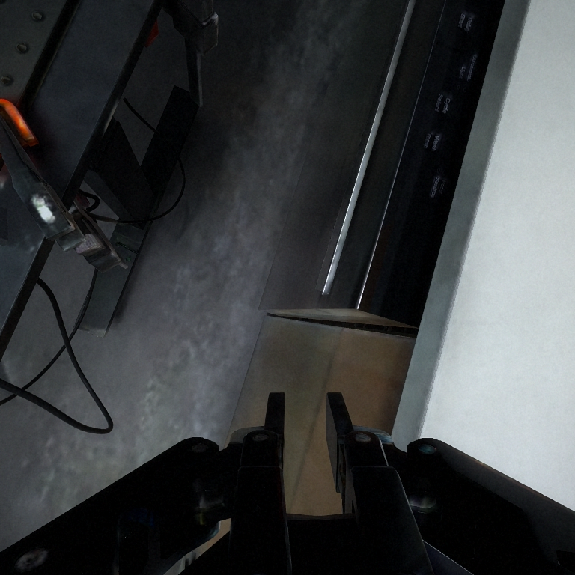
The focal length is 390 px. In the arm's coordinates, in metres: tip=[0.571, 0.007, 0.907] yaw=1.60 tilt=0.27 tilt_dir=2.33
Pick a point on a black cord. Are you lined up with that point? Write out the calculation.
Black cord: at (19, 391)
Where the gripper would land: (222, 325)
Error right in the picture: about -0.170 m
Error up in the picture: about -0.012 m
Picture right, in the arm's axes = (cos(yaw), sin(yaw)) = (cos(1.60), sin(1.60)) = (-0.029, 1.000)
Picture up, in the arm's axes = (-sin(yaw), cos(yaw)) = (-1.000, -0.029)
Move = error right * picture right + error up * picture up = -0.170 * (-0.029, 1.000) + (-0.012) * (-1.000, -0.029) = (0.017, -0.170) m
Target = tip + move = (0.571, 0.007) + (0.017, -0.170) = (0.588, -0.163) m
Distance to move = sqrt(0.017^2 + (-0.170)^2) = 0.171 m
Lined up (within 0.02 m)? 0.171 >= 0.02, so no
